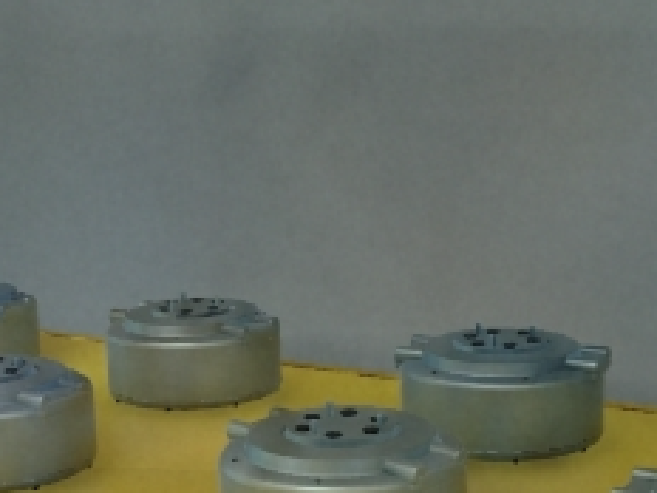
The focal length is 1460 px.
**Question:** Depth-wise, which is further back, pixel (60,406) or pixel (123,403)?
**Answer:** pixel (123,403)

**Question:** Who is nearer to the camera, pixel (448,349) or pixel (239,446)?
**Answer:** pixel (239,446)

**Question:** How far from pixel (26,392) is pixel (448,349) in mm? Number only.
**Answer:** 193

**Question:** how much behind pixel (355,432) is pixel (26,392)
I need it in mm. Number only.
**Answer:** 87

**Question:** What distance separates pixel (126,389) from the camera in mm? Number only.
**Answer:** 757

